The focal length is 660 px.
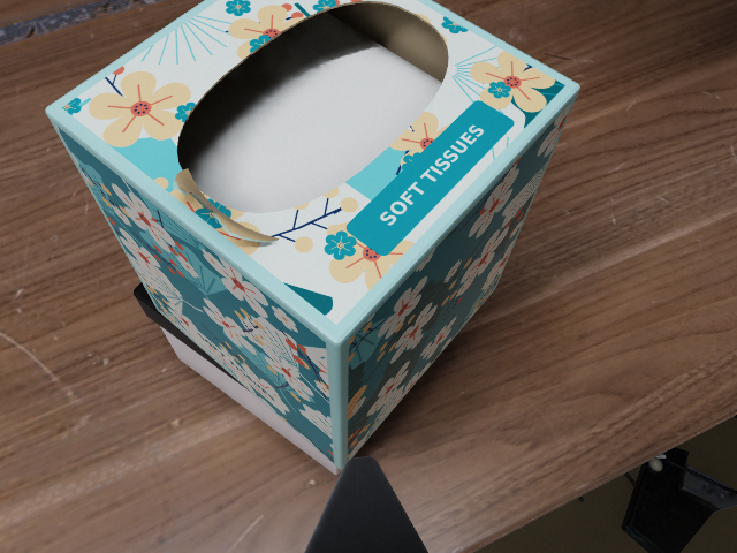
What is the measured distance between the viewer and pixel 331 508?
0.286ft

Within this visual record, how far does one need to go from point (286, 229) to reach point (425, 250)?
36mm

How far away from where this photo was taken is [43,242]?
1.358 ft

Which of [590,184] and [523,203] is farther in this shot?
[590,184]

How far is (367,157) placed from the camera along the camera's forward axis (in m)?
0.214

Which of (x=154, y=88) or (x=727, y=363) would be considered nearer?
(x=154, y=88)

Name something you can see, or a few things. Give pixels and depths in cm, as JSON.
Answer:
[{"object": "teal floral tissue box", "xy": [287, 248], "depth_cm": 16.7}]

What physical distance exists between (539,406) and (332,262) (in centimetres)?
24.3

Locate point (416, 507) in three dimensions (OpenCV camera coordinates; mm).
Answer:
(25, 119, 343)

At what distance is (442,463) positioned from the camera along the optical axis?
0.354m

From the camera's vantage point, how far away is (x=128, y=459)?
351mm

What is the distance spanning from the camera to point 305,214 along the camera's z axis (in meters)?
0.172

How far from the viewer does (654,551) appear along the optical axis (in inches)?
44.25

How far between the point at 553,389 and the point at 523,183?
0.195 m

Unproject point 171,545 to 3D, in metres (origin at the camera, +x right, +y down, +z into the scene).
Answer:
(-0.099, 0.134, 0.331)

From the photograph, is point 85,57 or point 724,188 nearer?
point 724,188

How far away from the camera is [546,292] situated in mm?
407

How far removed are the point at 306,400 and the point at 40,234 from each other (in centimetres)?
28.0
